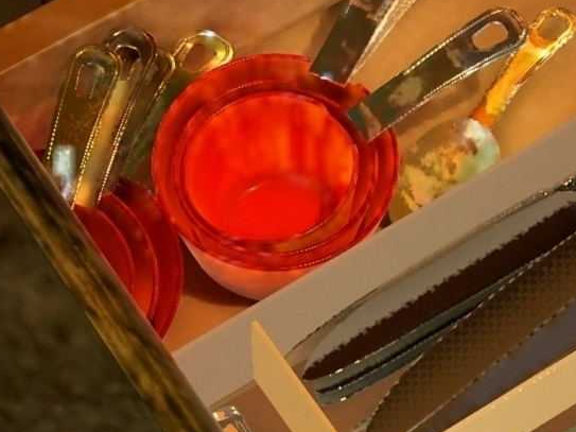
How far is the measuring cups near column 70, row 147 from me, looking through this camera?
32.9 inches
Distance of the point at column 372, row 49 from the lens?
34.4 inches
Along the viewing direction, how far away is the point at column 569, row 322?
33.3 inches
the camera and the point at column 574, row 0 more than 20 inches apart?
yes
